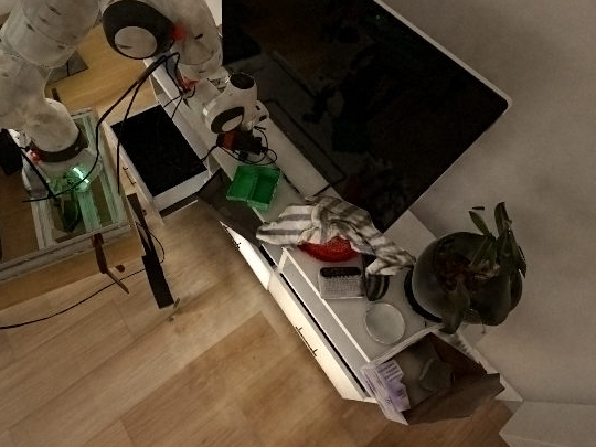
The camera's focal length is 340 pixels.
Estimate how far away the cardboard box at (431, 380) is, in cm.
85.8
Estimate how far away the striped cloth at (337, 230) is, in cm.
103.0
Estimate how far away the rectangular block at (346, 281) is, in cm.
106.7
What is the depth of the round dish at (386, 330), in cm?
106.5
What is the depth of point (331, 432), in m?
1.397
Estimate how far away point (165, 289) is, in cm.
151.1
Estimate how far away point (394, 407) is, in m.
0.813
